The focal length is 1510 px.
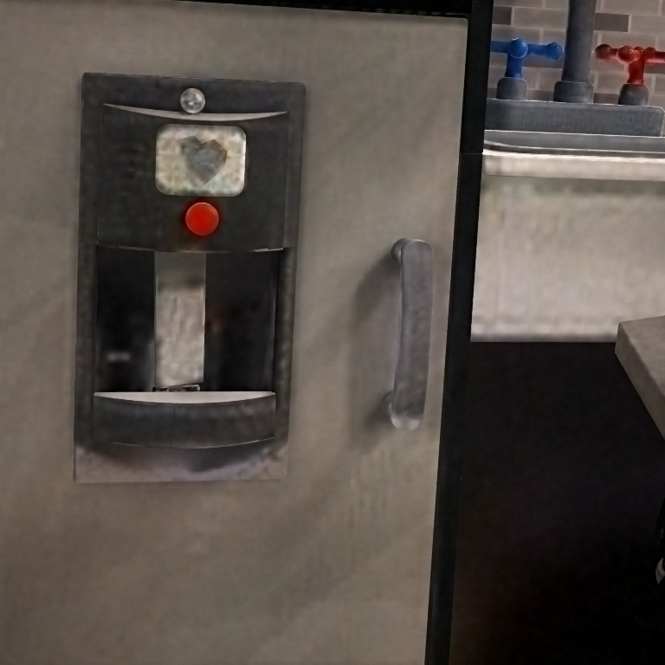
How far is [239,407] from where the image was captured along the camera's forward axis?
29.51 inches

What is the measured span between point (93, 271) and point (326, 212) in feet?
0.40

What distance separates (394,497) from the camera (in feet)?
2.63

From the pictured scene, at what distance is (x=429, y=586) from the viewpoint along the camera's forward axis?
0.82 m

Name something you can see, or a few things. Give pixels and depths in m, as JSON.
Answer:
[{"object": "red cross tap handle", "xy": [635, 67], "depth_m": 1.016}, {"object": "faucet", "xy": [581, 61], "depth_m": 1.000}, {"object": "sink basin", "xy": [580, 144], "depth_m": 0.985}, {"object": "blue cross tap handle", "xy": [517, 52], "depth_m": 0.967}]

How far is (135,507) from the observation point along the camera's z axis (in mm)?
768

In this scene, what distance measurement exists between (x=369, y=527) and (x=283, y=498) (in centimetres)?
5.1

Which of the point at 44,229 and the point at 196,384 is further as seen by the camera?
the point at 196,384

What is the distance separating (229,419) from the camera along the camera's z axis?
2.453ft

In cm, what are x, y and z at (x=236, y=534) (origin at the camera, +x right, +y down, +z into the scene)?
(-5.0, 10.5, 78.4)

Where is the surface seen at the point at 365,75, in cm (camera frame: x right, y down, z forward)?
(1.7, -12.9, 75.5)

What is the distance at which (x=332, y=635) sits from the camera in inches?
31.85

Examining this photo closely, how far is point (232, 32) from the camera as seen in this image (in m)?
0.73

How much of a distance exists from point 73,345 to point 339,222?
0.15 metres

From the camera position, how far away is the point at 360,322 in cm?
77.9

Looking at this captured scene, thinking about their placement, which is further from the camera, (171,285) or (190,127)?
(171,285)

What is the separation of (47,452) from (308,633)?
17.3 cm
